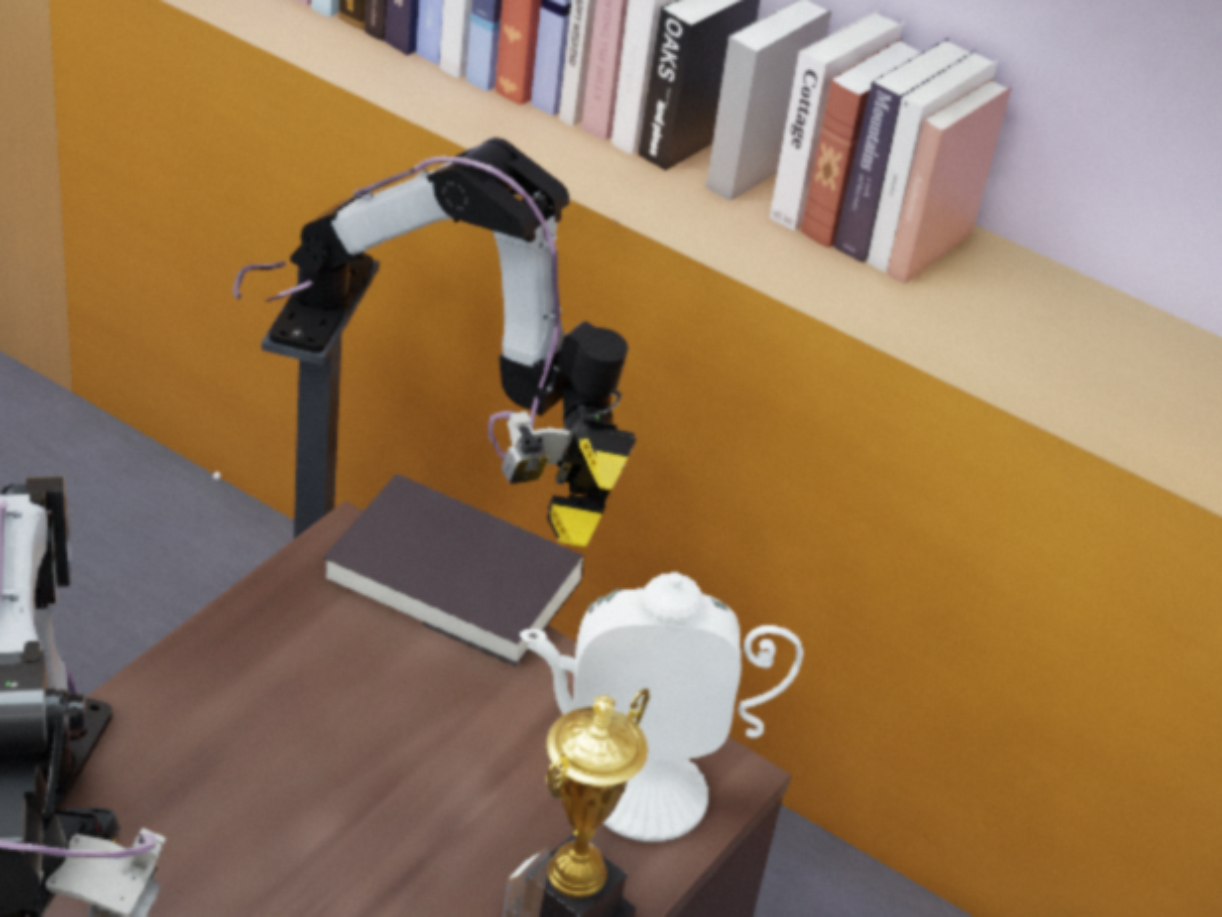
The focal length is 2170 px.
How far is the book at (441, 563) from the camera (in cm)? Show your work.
Physical size ≈ 24.3 cm
Edge pixels: (352, 524), (555, 613)
Apparent size = sqrt((555 - 352)^2 + (613 - 524)^2) = 222 px
Depth = focal length * physical size / apparent size = 2170 * 24.3 / 222 = 237.5 cm
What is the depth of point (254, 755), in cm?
214.1
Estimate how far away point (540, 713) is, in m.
2.23
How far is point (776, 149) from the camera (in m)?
2.69
